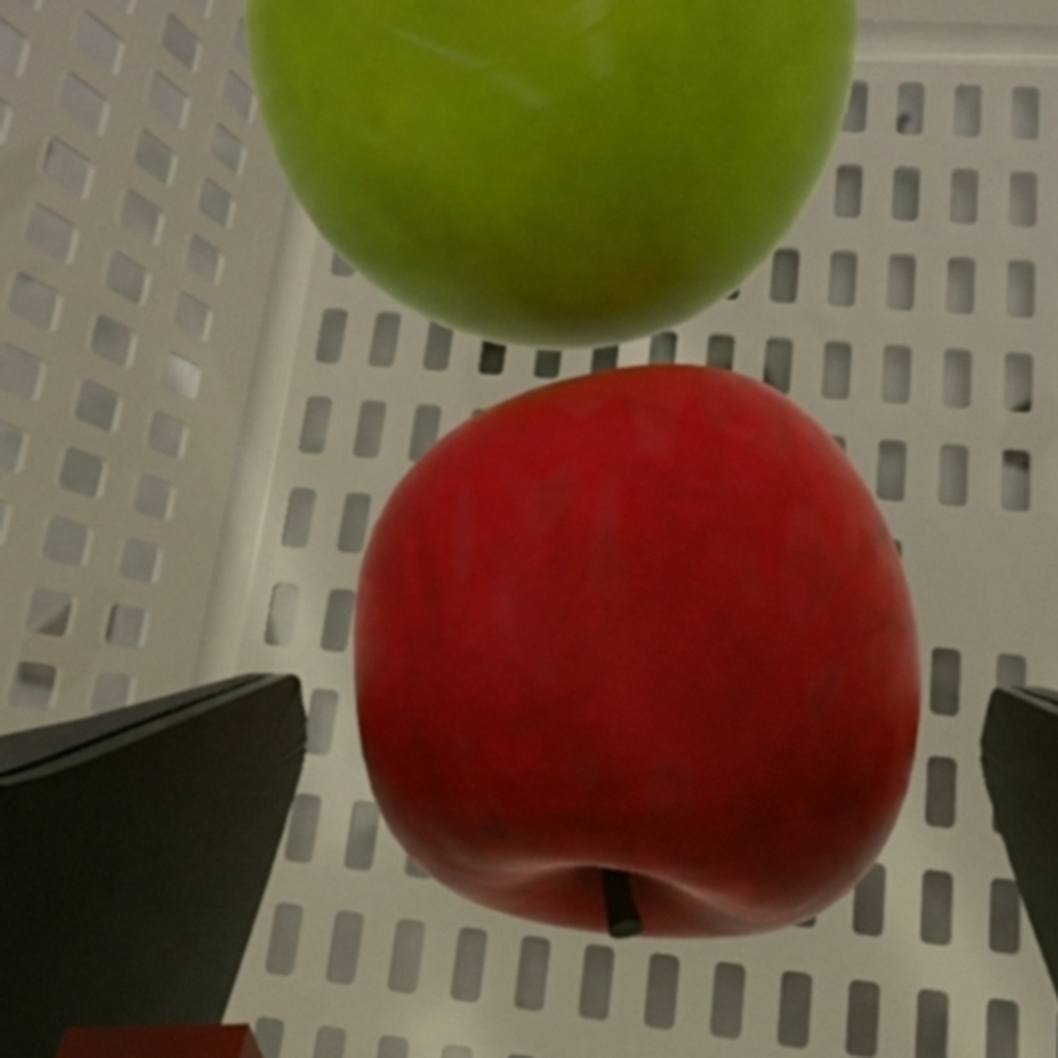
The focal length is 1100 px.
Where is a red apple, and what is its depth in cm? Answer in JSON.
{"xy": [704, 715], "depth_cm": 10.3}
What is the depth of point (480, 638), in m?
0.106
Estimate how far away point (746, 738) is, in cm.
10.4
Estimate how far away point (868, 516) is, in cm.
12.0
